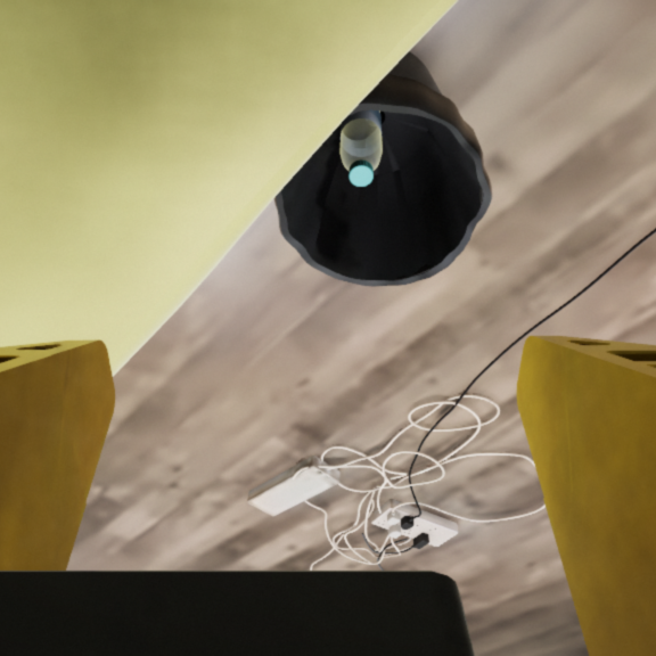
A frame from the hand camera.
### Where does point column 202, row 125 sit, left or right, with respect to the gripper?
Going by the photo, left.

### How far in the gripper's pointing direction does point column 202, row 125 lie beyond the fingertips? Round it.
Looks like 0.11 metres.

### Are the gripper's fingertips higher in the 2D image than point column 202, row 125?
No.

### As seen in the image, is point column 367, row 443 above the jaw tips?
No.

